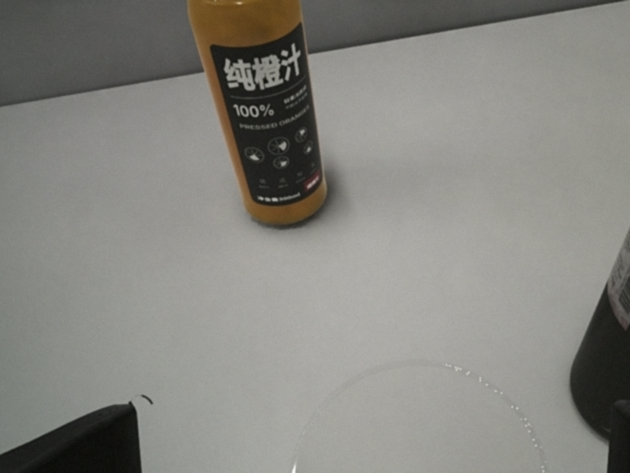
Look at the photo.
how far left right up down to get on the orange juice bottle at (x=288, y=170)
Left 0.056 m, up 0.040 m
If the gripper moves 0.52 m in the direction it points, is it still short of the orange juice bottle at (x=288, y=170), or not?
No
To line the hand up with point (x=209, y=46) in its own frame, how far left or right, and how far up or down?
Left 0.082 m, up 0.101 m
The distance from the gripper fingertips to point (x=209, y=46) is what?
Approx. 0.215 m
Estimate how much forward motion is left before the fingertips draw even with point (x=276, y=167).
Approx. 0.213 m
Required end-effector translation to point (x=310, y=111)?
Left 0.042 m, up 0.072 m, forward 0.212 m
